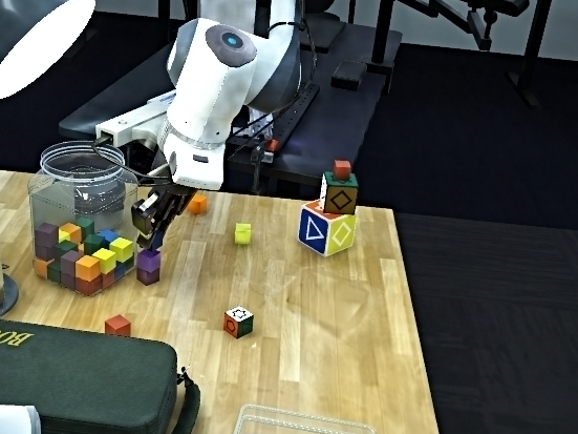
### Kindly provide the distance between the surface at column 483, row 426 and the surface at column 369, row 84.
A: 0.95 m
B: 1.39 m
A: 0.95 m

### Quick one: depth of the large puzzle cube at column 315, row 231?
A: 0.46 m
B: 0.78 m
C: 1.32 m
C: 1.32 m

### Could you work out the distance between the surface at column 99, row 136 and the multicoloured puzzle cube at column 343, row 202?
A: 0.25 m
B: 0.44 m
B: 0.44 m

### I want the one farther from the camera, the multicoloured puzzle cube at column 343, row 202 or the small puzzle cube at column 242, row 326.
A: the multicoloured puzzle cube
B: the small puzzle cube
A: the multicoloured puzzle cube

### Please report the distance between the lens and the surface at column 483, row 426.
A: 1.02 m
B: 2.08 m
C: 0.50 m
D: 0.24 m
B: 2.08 m

### How far is the surface at column 388, row 62 from me, looking through this camera?
A: 1.43 m
B: 2.13 m
C: 4.73 m
D: 3.17 m
B: 2.13 m

### Need to know how much deeper the surface at column 369, row 84 is than the surface at column 284, row 239.
A: 0.66 m
B: 1.41 m
A: 0.66 m

### camera to the surface at column 99, row 136 longer than camera to the surface at column 423, row 319?
A: Yes
B: No
B: No

